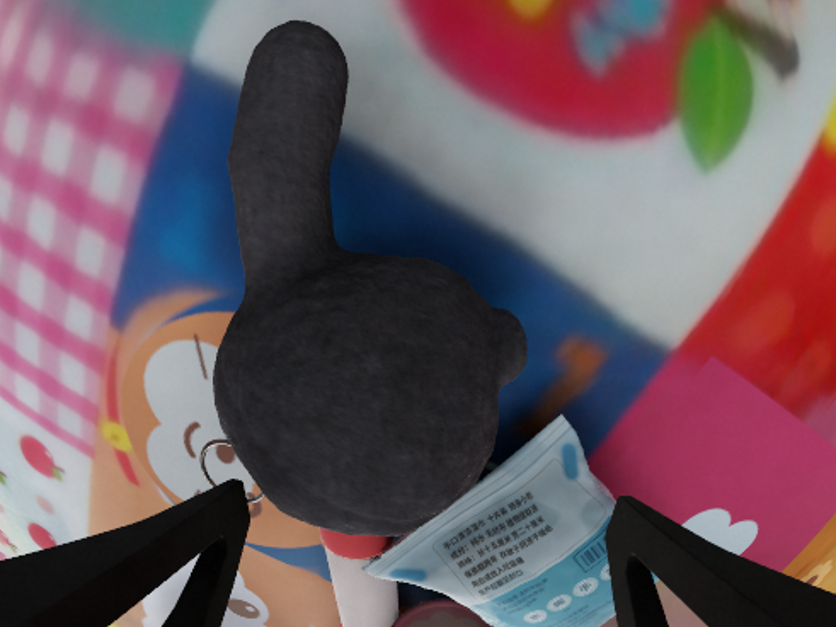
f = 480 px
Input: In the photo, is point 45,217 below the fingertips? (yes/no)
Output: no
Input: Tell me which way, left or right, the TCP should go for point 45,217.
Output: left
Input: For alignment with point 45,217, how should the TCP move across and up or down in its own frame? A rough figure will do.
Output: left by 0.15 metres, up by 0.07 metres
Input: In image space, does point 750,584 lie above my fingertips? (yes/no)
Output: no
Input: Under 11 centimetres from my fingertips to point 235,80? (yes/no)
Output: no
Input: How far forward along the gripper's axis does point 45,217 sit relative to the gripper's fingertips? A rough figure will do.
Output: 0.06 metres
